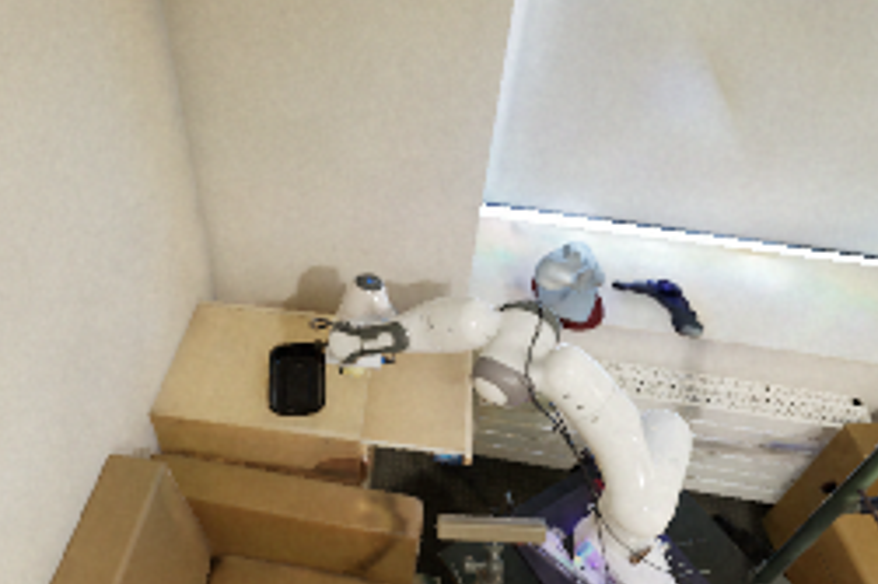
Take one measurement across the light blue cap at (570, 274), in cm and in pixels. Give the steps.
True span: about 21.5 cm
Edges: (570, 242), (570, 318)
Span in the image = 318 - 242 = 76 px
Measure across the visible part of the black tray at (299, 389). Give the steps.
True span: about 20.5 cm
Edges: (295, 342), (295, 416)
Span in the image = 416 - 342 = 74 px
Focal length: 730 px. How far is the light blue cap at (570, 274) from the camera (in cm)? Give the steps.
Depth = focal length * true span / span in the image = 730 * 21.5 / 76 = 206.5 cm
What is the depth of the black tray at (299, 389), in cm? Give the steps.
Depth = focal length * true span / span in the image = 730 * 20.5 / 74 = 202.2 cm
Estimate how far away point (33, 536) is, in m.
1.41
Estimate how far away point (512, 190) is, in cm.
235.2
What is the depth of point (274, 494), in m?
1.79
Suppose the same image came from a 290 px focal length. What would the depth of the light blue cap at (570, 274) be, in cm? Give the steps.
Depth = focal length * true span / span in the image = 290 * 21.5 / 76 = 82.0 cm
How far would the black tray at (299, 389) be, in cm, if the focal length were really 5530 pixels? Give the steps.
Depth = focal length * true span / span in the image = 5530 * 20.5 / 74 = 1532.0 cm
